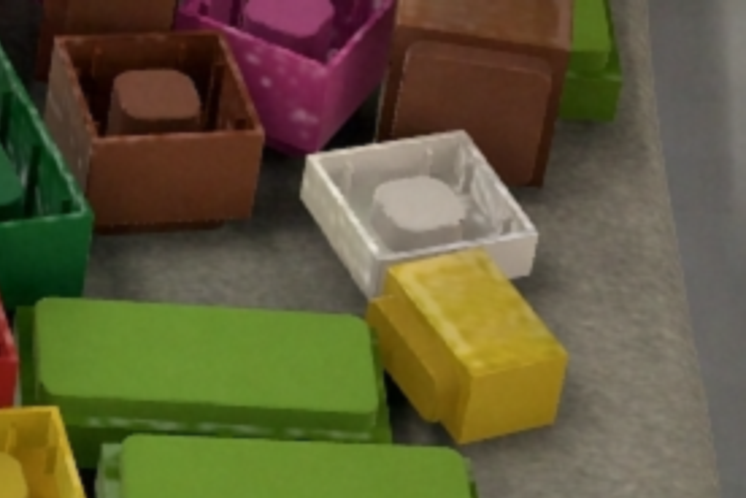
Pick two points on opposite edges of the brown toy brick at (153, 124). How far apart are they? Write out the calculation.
Real size ≈ 3.7 cm
Endpoints: (149, 33), (158, 232)
Size in the image = √((158 − 149)² + (232 − 33)²) = 199 px
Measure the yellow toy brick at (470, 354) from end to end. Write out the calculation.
Real size ≈ 3.7 cm
Endpoints: (398, 265), (529, 427)
Size in the image = √((529 − 398)² + (427 − 265)²) = 208 px
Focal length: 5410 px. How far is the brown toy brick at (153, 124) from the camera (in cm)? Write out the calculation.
Distance from the camera = focal length × real size ÷ size in the image = 5410 × 3.7 ÷ 199 = 100.6 cm
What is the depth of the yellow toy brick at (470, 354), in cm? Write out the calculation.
Distance from the camera = focal length × real size ÷ size in the image = 5410 × 3.7 ÷ 208 = 96.2 cm
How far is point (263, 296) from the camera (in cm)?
97.0
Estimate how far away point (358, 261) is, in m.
0.96
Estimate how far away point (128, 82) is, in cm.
97.8
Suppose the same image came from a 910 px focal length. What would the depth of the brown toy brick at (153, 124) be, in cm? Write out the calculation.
Distance from the camera = focal length × real size ÷ size in the image = 910 × 3.7 ÷ 199 = 16.9 cm
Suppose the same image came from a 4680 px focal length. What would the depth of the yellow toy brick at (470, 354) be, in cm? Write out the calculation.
Distance from the camera = focal length × real size ÷ size in the image = 4680 × 3.7 ÷ 208 = 83.2 cm
